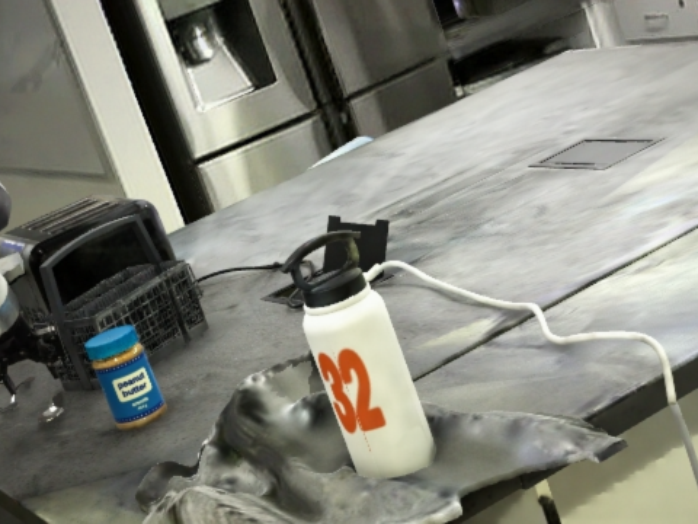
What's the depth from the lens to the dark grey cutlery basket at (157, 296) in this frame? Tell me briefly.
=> 8.6 feet or so.
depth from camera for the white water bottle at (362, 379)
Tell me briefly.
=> Maybe 5.9 feet.
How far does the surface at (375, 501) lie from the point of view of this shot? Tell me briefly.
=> 5.8 feet.
